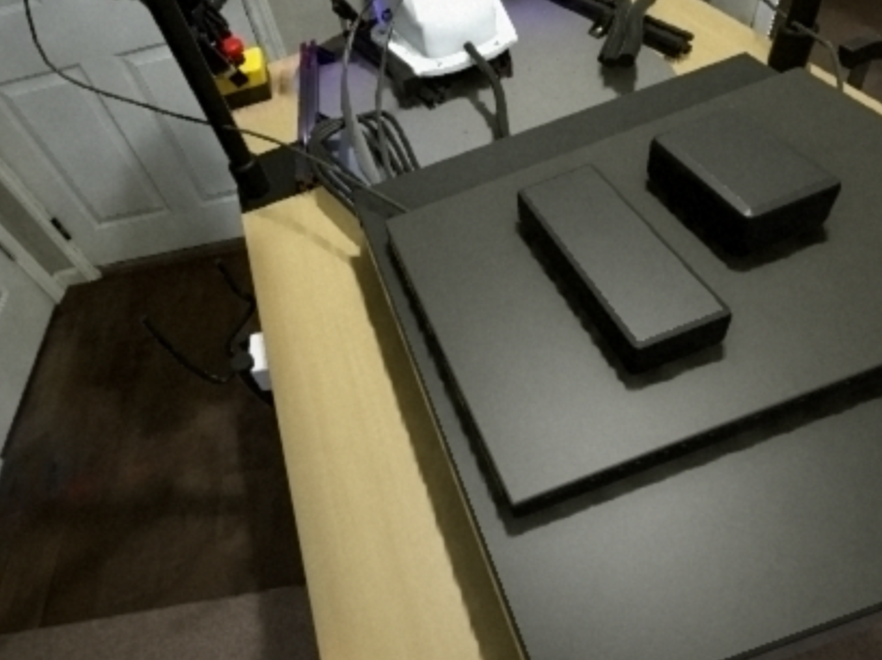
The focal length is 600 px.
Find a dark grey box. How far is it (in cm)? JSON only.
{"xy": [708, 162], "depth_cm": 41.8}
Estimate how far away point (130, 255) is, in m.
2.306
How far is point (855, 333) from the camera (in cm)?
36.0
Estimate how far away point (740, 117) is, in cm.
44.0
